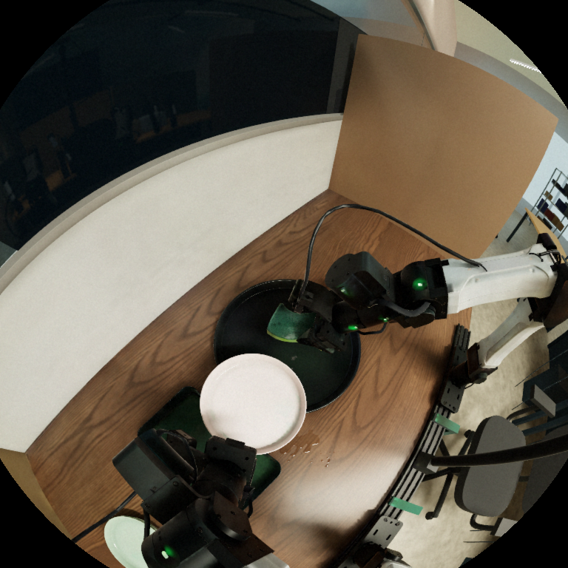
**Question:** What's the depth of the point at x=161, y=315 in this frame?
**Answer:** roughly 0.570 meters

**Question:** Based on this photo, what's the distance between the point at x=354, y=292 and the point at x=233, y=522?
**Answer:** roughly 0.277 meters

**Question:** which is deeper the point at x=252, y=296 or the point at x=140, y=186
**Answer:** the point at x=252, y=296

